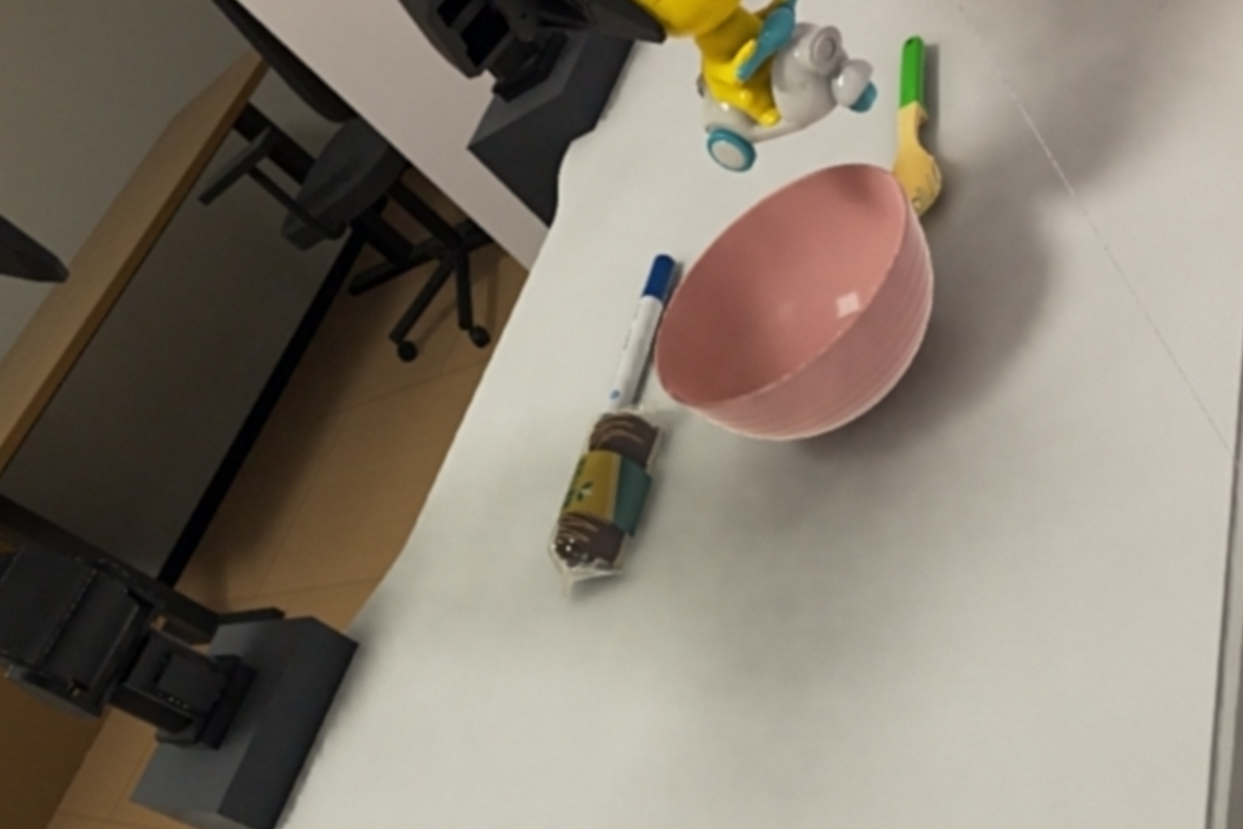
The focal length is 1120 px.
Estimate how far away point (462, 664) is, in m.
0.683
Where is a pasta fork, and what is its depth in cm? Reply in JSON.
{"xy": [925, 181], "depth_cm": 62.7}
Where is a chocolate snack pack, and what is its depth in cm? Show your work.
Position in the image: (622, 453)
Edge pixels: (569, 486), (642, 510)
Size in the image = √((642 − 569)² + (510 − 486)²) = 77 px
True size ≈ 4.4 cm
Depth = focal length × true size / size in the image = 1120 × 4.4 / 77 = 64.0 cm
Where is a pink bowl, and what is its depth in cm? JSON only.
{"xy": [801, 303], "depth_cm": 61.3}
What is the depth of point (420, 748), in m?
0.664
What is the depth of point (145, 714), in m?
0.731
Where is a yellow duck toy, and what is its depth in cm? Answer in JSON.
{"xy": [756, 63], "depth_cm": 47.9}
